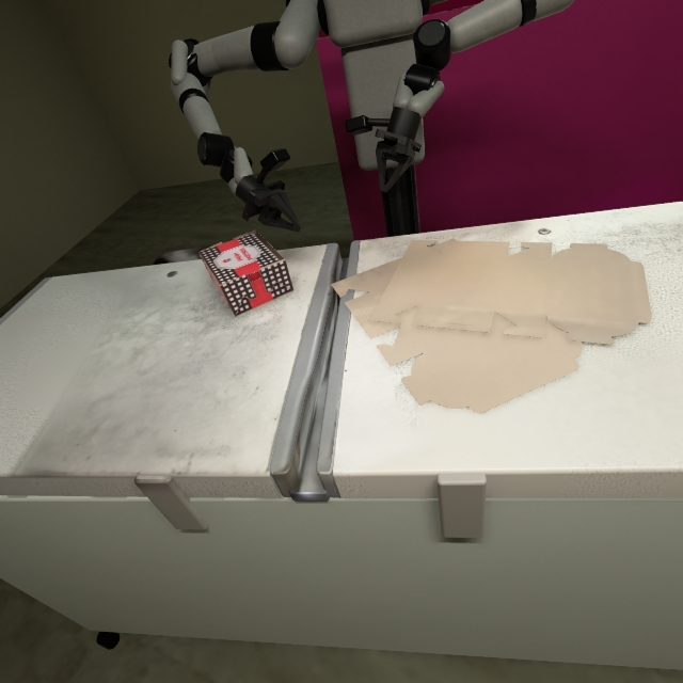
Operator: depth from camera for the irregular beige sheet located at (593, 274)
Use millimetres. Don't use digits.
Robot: seven hundred seventy-five millimetres
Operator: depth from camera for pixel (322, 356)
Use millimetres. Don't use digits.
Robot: seven hundred seventy-one millimetres
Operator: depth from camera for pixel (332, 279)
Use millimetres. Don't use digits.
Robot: nine hundred thirty-five millimetres
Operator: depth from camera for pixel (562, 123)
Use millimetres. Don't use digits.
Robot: one thousand five hundred fifty-four millimetres
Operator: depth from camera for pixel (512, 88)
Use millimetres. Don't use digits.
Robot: one thousand four hundred ninety-eight millimetres
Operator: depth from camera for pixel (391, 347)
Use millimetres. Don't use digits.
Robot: seven hundred thirty-four millimetres
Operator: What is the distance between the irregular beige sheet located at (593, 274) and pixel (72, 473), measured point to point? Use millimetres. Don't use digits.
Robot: nine hundred twenty-one millimetres
